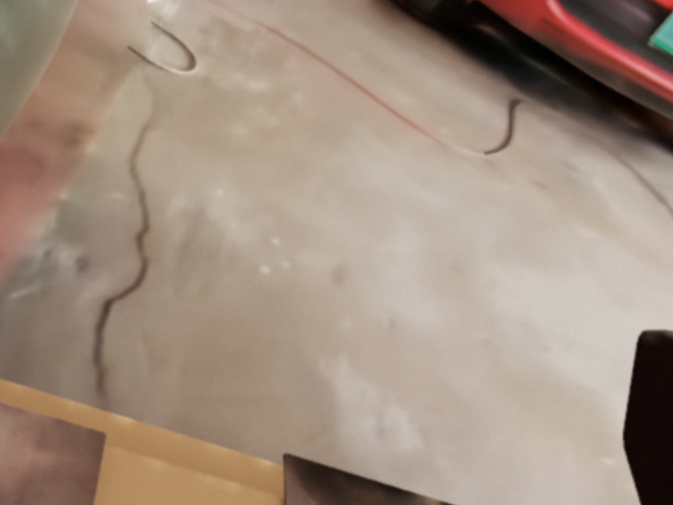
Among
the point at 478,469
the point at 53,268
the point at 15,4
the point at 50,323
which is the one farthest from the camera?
the point at 478,469

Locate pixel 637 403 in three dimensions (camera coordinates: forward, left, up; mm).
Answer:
(98, -32, -16)

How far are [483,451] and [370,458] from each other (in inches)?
12.00

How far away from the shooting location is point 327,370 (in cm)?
183.6

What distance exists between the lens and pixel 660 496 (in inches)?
3.62

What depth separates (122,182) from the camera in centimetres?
195.3

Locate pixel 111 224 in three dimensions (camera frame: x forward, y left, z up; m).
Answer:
(1.832, 0.452, 0.055)

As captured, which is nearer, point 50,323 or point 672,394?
point 672,394

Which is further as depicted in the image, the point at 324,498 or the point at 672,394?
the point at 324,498

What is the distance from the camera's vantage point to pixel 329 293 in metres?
2.037

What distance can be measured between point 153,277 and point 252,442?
39.8cm

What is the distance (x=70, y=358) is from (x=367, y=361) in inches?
25.66

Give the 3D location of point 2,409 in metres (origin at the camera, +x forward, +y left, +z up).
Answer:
(0.264, 0.097, -0.046)

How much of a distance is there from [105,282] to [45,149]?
38.4 cm

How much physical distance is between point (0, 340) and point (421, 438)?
0.829 metres

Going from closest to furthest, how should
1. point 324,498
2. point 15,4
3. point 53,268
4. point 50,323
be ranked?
1. point 324,498
2. point 15,4
3. point 50,323
4. point 53,268

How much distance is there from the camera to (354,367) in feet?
6.189

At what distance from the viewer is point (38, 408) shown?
31.0 centimetres

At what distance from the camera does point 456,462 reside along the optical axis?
1.829m

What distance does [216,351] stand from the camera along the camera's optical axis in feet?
5.623

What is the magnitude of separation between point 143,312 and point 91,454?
1.453 metres

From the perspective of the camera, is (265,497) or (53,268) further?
(53,268)

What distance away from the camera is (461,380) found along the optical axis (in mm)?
2048
